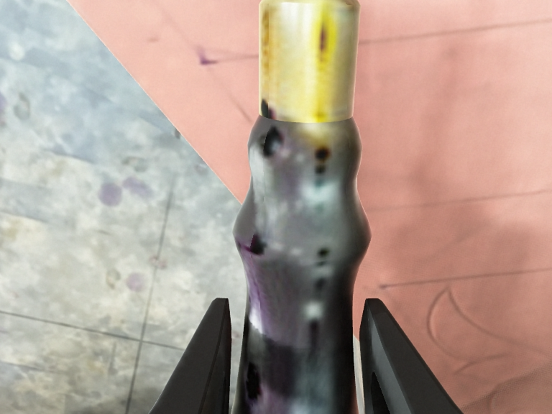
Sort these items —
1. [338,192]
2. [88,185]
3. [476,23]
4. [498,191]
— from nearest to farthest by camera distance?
[338,192] < [476,23] < [498,191] < [88,185]

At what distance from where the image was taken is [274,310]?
0.298 feet

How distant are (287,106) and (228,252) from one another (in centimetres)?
26.6

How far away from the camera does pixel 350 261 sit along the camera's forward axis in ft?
0.284

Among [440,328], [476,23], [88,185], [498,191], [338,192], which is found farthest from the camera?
[88,185]

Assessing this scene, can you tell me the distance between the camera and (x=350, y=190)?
0.283 feet

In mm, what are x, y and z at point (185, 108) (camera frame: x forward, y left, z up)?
(154, 29, 31)

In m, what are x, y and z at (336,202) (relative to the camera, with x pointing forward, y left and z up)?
(0.084, -0.010, 0.001)

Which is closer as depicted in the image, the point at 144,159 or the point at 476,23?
the point at 476,23

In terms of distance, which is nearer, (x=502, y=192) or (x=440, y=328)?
(x=502, y=192)

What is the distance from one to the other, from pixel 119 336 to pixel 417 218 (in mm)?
275

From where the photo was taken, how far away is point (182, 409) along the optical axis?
0.073m

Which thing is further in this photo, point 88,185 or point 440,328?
point 88,185

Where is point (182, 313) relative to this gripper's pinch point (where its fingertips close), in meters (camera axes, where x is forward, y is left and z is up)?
(0.248, 0.074, -0.055)

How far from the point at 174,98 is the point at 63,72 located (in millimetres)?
173

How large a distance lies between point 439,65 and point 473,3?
0.063 feet

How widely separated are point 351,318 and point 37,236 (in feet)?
0.964

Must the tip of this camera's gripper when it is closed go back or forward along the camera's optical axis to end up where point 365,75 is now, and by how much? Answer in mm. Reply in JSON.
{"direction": "forward", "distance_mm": 41}

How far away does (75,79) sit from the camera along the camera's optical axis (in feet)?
0.954

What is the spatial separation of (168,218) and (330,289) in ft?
0.831

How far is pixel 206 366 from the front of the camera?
0.082 metres

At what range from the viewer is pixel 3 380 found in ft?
1.247

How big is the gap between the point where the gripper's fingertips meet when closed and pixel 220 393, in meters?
0.024

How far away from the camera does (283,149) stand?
80 mm

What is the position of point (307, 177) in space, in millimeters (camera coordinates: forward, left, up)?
(81, -5, 5)

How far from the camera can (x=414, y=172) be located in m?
0.162

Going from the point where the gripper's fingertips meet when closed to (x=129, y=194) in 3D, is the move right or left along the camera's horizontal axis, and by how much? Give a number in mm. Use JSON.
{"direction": "left", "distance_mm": 102}
